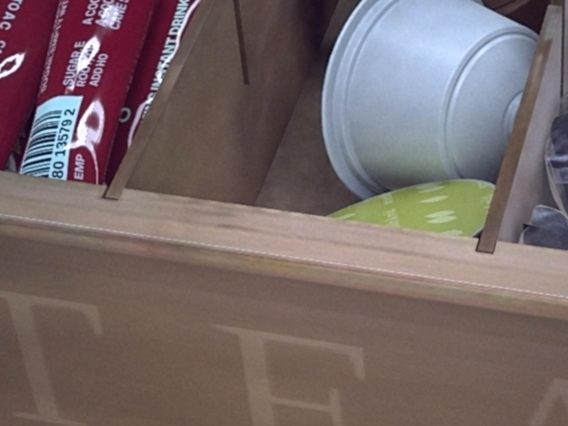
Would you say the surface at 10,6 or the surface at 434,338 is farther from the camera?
the surface at 10,6
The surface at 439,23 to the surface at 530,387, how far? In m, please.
0.094 metres
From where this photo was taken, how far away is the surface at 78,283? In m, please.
0.350 metres
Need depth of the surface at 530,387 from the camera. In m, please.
0.335 metres
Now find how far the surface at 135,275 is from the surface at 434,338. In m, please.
0.056 metres
